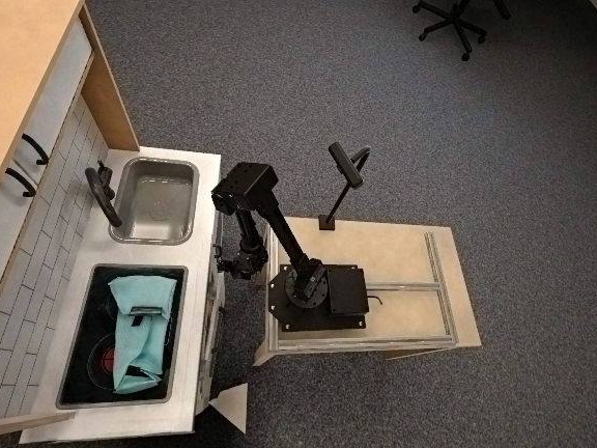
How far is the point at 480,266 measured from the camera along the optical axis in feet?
5.086

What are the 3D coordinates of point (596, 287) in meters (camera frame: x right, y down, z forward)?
(1.626, 0.347, 1.628)

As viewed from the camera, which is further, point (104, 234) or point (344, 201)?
point (344, 201)

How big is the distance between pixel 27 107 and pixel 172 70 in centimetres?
157.5

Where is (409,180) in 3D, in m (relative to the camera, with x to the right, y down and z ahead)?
(0.617, -0.237, 1.713)

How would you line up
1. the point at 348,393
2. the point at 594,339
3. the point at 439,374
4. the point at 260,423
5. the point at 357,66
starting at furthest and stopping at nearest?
the point at 357,66
the point at 594,339
the point at 439,374
the point at 348,393
the point at 260,423

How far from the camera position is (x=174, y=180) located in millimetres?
917

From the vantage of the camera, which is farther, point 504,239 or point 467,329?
point 504,239

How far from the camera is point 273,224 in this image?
0.526 m

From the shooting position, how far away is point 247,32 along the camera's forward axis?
6.560 ft

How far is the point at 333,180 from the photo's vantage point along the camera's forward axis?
5.296ft

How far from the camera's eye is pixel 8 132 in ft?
1.169

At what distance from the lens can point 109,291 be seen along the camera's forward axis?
0.703 m

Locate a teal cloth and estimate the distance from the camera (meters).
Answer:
(140, 295), 0.686 meters

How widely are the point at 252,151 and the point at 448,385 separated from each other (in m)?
1.361

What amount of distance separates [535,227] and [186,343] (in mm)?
1925

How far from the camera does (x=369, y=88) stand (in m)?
1.993

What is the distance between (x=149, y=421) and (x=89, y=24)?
2.358 ft
